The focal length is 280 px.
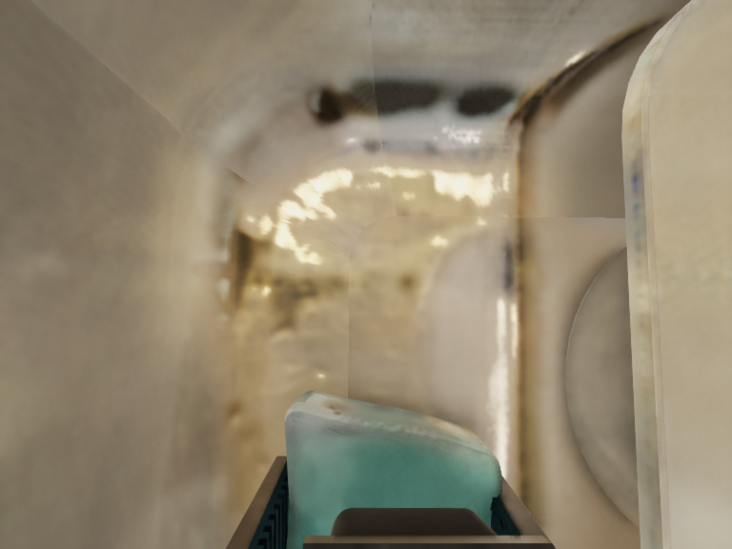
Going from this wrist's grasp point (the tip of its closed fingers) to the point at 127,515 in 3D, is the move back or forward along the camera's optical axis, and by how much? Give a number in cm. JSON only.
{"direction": "back", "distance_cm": 2.0}

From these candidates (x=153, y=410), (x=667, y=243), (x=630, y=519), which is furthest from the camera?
(x=630, y=519)

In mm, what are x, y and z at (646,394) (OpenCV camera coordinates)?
(78, 33, 77)

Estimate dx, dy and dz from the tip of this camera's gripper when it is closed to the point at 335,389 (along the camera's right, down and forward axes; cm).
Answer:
(-2.2, -3.1, 2.1)

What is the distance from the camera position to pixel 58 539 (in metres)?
0.074

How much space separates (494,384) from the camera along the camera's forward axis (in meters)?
0.135

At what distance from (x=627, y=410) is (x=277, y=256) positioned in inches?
6.41

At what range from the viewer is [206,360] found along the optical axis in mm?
123

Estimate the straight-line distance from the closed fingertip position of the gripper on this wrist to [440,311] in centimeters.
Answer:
7.8

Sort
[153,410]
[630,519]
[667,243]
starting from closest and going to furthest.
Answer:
[667,243]
[153,410]
[630,519]

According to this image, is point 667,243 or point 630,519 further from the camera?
point 630,519

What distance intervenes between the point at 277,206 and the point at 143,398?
0.095 m

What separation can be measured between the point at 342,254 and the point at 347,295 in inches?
0.81

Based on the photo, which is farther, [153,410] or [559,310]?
[559,310]

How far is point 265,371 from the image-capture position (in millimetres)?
133

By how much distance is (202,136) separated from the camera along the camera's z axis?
11.7 centimetres

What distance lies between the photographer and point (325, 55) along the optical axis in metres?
0.124

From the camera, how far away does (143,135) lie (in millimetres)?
95

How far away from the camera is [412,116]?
14.2 cm

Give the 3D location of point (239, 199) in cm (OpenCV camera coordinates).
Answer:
(-6.1, -3.6, 13.4)

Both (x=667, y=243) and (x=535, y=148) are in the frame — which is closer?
(x=667, y=243)

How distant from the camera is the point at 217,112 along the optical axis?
117 mm

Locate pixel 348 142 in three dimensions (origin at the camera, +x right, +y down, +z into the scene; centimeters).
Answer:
(-0.9, -6.8, 14.3)

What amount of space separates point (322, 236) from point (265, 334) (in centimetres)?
5.5

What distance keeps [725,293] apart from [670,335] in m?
0.020

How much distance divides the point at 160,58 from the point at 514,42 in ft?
0.453

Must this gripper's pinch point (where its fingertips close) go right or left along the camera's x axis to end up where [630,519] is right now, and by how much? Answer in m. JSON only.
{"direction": "right", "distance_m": 0.115}
